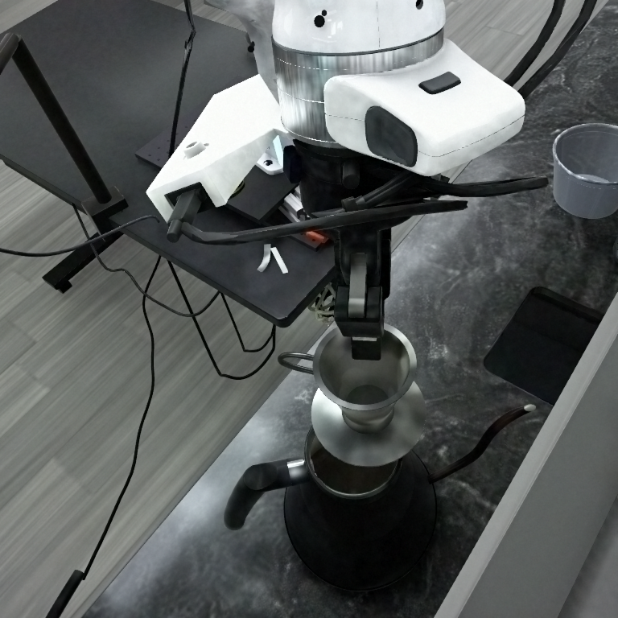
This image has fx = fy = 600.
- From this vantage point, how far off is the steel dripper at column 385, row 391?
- Approx. 47.0 centimetres
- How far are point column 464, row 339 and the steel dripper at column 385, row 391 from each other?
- Approx. 27.6 centimetres
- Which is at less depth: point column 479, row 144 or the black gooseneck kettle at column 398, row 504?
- Point column 479, row 144
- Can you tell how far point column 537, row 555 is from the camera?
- Approx. 15.0 centimetres
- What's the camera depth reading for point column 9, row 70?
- Approx. 143.3 centimetres
